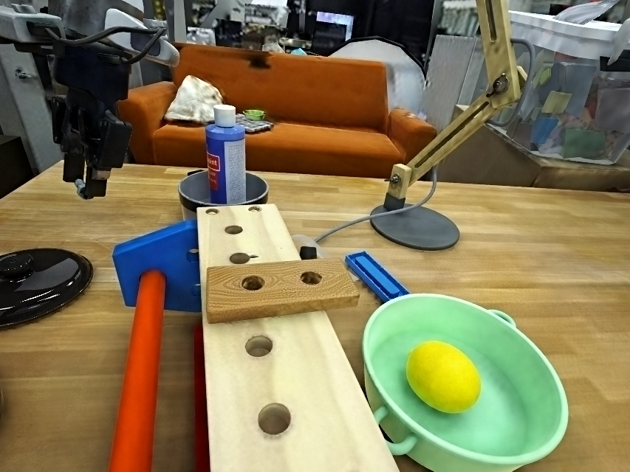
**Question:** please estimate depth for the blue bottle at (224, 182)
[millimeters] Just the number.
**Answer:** 469

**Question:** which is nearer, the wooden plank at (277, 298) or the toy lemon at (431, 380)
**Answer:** wooden plank

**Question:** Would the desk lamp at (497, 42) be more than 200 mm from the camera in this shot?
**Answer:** yes

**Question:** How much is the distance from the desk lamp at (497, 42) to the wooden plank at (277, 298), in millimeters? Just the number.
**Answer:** 403

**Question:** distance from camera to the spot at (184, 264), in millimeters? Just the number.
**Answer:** 310

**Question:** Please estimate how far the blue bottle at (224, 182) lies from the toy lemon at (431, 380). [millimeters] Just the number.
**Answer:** 350

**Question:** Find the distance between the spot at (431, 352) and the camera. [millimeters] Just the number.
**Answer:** 276

